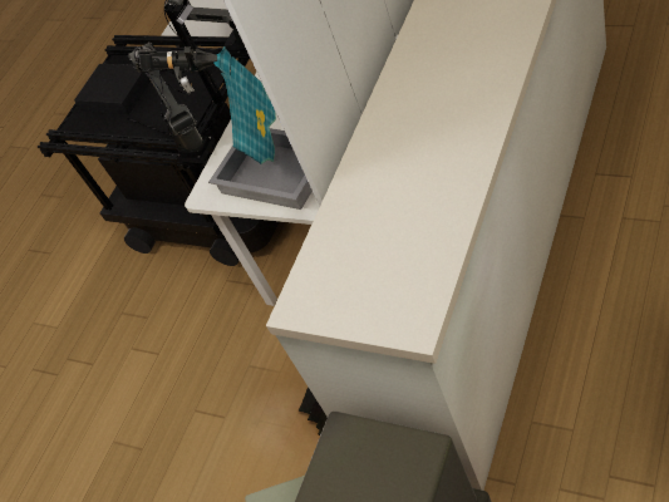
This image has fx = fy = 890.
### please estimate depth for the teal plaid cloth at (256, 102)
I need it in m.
3.19 m

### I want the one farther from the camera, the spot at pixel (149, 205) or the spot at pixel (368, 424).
the spot at pixel (149, 205)

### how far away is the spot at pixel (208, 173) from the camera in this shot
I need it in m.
3.40 m

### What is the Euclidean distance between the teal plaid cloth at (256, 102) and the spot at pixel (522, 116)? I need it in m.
0.94 m

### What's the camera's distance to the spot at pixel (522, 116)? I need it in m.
3.00 m

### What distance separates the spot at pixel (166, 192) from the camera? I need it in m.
4.03 m

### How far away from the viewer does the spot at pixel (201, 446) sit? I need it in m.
3.57 m

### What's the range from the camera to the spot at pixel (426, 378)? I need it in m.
2.52 m

